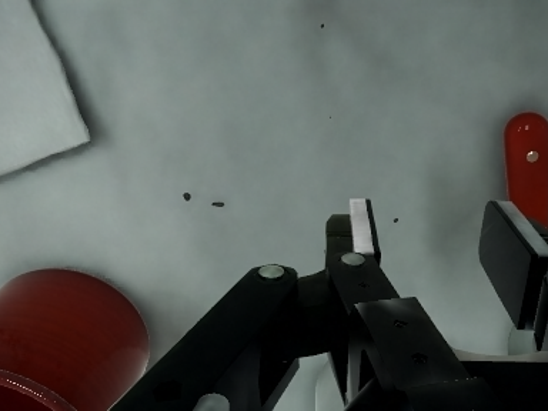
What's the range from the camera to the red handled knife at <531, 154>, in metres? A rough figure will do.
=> approximately 0.21 m
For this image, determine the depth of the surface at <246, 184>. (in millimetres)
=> approximately 237 mm
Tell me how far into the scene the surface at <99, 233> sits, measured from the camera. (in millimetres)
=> approximately 252 mm
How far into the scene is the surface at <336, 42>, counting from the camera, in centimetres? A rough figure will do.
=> approximately 21 cm
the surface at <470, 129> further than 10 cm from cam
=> yes
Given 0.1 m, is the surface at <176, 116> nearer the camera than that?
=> no
